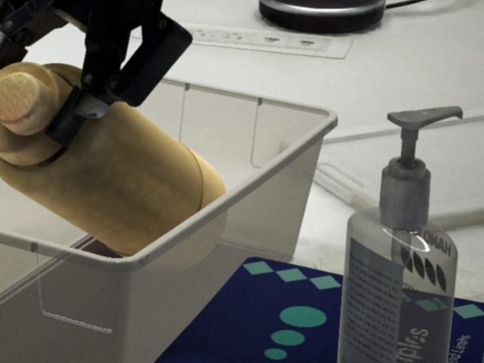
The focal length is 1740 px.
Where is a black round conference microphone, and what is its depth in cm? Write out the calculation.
Pixel: (311, 13)
Endpoints: (259, 2), (383, 8)
Apparent size = sqrt((383 - 259)^2 + (8 - 2)^2) = 124 px
Physical size: about 13.4 cm
Depth = focal length * physical size / apparent size = 1740 * 13.4 / 124 = 188.0 cm
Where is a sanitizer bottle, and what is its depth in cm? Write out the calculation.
Pixel: (417, 255)
Endpoints: (346, 230), (451, 238)
Apparent size = sqrt((451 - 346)^2 + (238 - 230)^2) = 105 px
Physical size: about 6.1 cm
Depth = focal length * physical size / apparent size = 1740 * 6.1 / 105 = 101.1 cm
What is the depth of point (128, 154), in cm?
113.9
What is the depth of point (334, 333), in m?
1.098
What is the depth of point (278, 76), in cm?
172.1
